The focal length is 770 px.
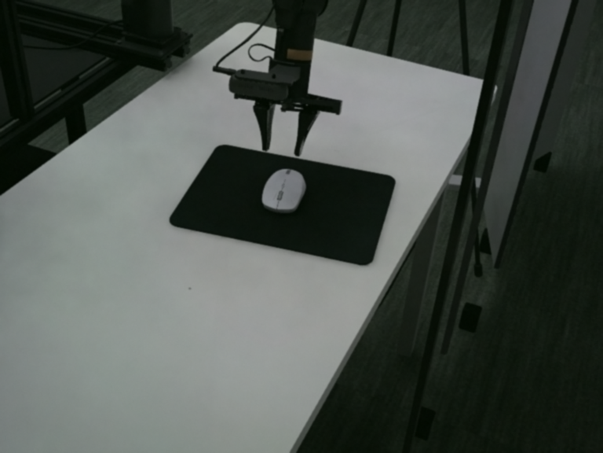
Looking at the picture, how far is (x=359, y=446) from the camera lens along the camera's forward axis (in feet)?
5.793

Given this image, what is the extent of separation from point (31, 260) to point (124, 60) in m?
0.601

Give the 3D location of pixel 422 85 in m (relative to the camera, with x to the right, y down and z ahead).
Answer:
(0.244, -0.286, 1.565)

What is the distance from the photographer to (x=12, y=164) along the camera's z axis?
64.91 inches

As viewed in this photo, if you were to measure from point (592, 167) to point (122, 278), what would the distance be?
7.068 ft

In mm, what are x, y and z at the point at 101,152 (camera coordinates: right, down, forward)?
(-338, -124, 1305)

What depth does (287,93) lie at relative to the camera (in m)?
1.098

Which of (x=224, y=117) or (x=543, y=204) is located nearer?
(x=224, y=117)

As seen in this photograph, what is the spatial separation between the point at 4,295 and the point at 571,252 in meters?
1.823

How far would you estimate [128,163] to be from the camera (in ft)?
4.210

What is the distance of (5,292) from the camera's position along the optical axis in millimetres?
1027

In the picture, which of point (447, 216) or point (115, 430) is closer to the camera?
point (115, 430)

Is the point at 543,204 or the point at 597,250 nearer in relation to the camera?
the point at 597,250

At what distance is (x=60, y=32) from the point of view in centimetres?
157.3

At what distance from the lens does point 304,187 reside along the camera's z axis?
1232mm

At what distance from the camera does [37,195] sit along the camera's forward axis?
120.1 centimetres

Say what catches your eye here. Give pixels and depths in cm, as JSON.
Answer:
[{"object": "grey mouse", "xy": [275, 198], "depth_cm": 119.0}]

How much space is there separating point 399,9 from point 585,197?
3.234 ft
